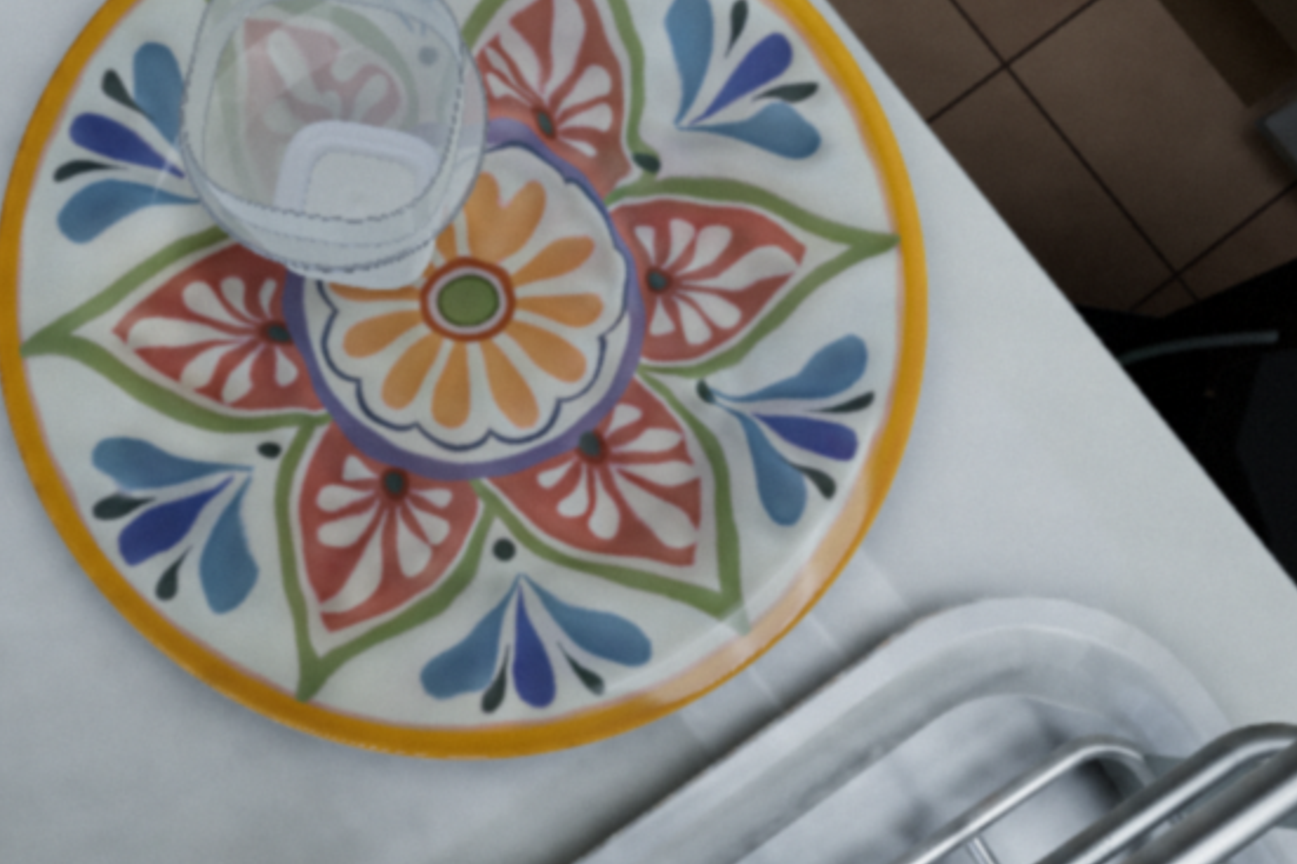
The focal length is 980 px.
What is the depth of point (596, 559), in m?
0.279
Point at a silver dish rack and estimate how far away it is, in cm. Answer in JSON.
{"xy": [1201, 836], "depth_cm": 15.4}
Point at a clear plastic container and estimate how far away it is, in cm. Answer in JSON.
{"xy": [278, 147], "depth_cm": 28.2}
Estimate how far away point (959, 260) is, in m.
0.298
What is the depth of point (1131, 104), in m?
1.269
